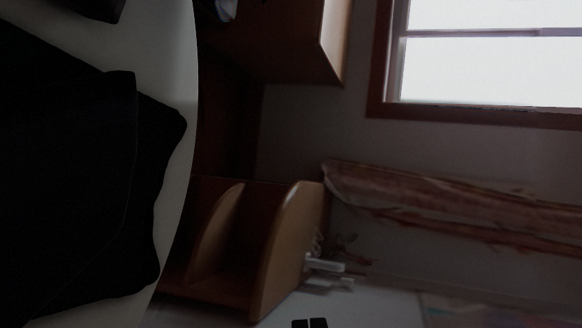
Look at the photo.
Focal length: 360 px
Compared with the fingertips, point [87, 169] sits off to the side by 18cm left.
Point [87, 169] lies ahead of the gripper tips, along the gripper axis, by 16cm.
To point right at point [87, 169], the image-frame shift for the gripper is up.
